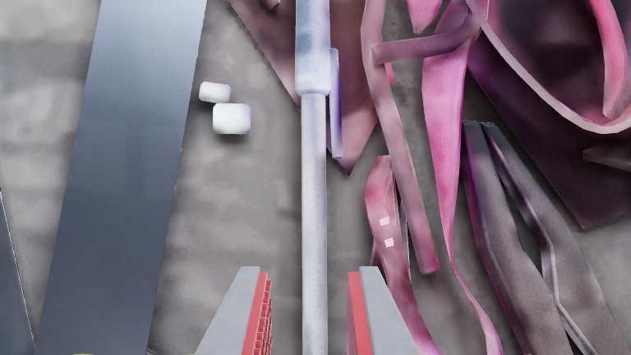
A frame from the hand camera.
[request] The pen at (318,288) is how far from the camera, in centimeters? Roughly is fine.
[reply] about 21 centimeters
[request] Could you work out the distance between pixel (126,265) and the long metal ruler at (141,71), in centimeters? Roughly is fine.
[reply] about 5 centimeters
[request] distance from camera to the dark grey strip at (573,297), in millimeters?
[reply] about 217 millimeters
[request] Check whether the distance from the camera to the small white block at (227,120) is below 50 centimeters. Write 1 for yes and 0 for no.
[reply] 1
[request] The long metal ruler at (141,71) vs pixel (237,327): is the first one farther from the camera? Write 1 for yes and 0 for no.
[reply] 1
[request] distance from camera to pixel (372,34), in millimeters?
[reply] about 218 millimeters
